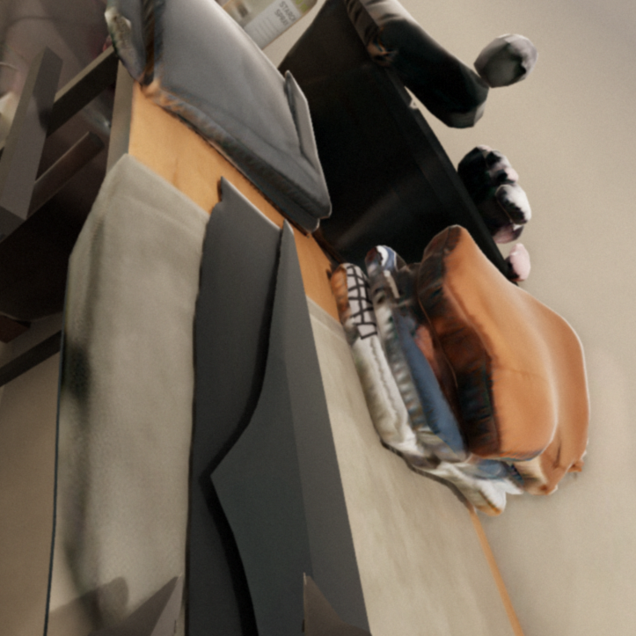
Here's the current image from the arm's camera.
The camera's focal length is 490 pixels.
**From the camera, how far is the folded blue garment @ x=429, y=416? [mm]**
around 368 mm

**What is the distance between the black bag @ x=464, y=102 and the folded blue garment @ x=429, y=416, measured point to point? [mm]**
around 300 mm

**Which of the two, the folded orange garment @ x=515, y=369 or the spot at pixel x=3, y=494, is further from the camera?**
the spot at pixel x=3, y=494

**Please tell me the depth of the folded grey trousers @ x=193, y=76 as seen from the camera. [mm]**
around 313 mm

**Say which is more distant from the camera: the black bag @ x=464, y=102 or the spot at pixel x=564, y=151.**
the spot at pixel x=564, y=151

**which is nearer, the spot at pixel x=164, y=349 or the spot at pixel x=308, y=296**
the spot at pixel x=164, y=349

